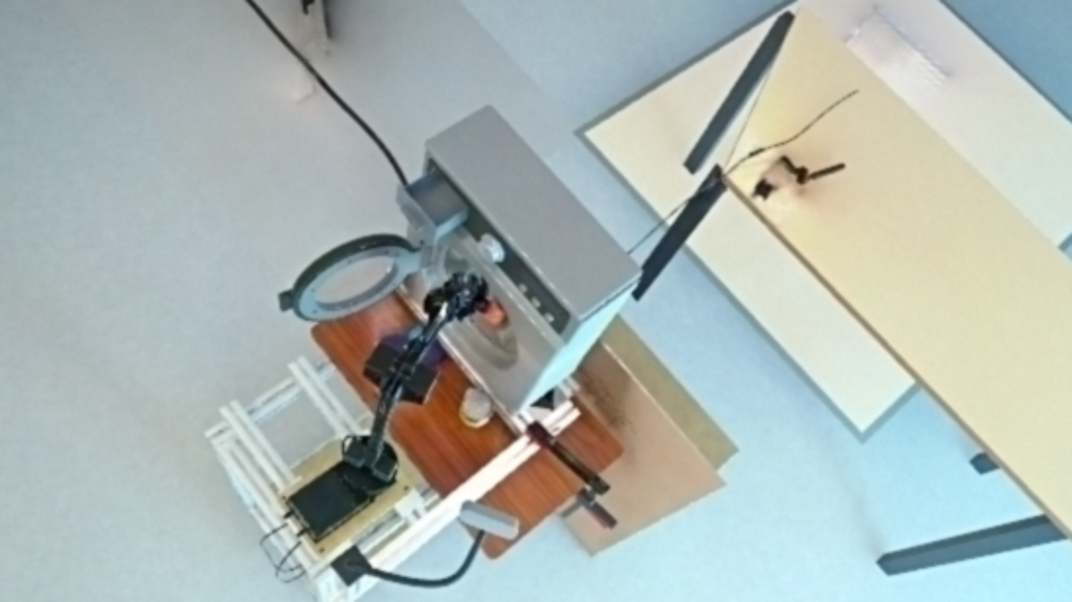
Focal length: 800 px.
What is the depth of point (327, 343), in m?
1.652
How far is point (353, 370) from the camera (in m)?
1.640
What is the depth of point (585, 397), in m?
1.766
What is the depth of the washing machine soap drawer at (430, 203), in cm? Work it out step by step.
Actual size ≈ 10.1 cm
Edges: (411, 181), (451, 228)
Apparent size = √((451 - 411)² + (228 - 181)²) = 62 px
Depth = focal length · actual size / apparent size = 800 · 10.1 / 62 = 130.3 cm
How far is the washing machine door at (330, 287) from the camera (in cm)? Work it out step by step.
Actual size ≈ 26.9 cm
Edges: (282, 312), (414, 246)
Apparent size = √((414 - 282)² + (312 - 246)²) = 148 px
Depth = focal length · actual size / apparent size = 800 · 26.9 / 148 = 145.4 cm
